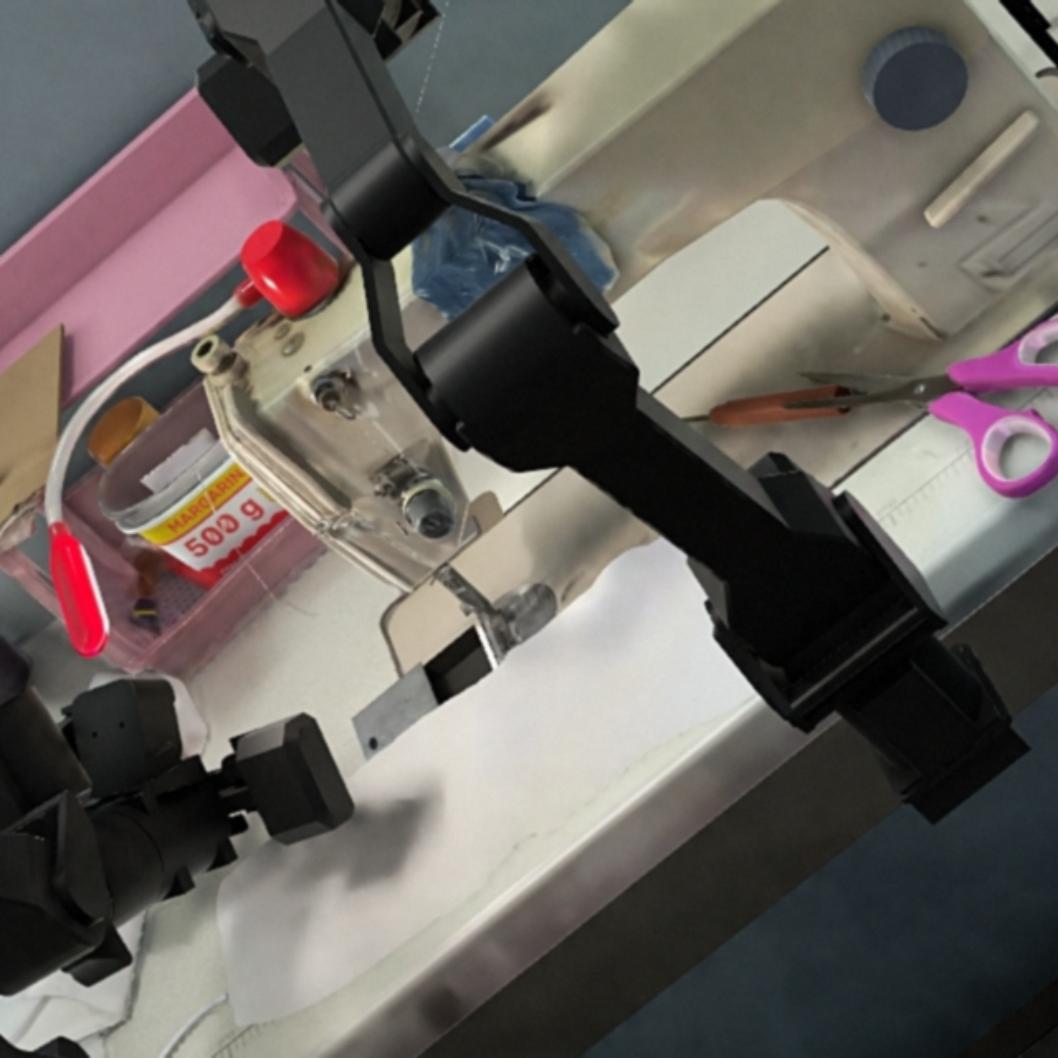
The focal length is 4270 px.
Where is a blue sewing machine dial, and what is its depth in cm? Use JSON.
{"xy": [903, 78], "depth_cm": 209.6}
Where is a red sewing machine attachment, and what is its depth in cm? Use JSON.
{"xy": [285, 258], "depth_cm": 217.8}
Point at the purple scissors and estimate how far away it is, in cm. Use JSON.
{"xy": [1012, 376], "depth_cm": 212.6}
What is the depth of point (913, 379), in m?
2.182
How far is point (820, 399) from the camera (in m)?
2.217
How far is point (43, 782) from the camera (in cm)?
218.0
